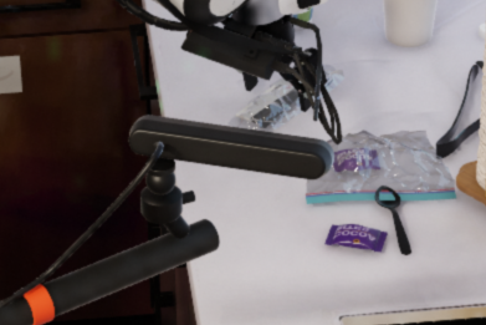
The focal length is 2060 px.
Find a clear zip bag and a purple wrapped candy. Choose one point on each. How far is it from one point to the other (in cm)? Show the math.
Clear zip bag: at (377, 167), depth ≈ 262.0 cm
Purple wrapped candy: at (364, 234), depth ≈ 249.3 cm
Gap across the image ≈ 8.3 cm
Depth gap = 262.0 - 249.3 = 12.7 cm
Total distance = √(gap across the image² + depth gap²) = √(8.3² + 12.7²) = 15.2 cm
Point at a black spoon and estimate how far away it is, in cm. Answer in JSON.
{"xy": [403, 247], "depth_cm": 249.1}
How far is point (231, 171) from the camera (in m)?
2.653
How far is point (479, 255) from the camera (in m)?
2.480
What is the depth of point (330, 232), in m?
2.520
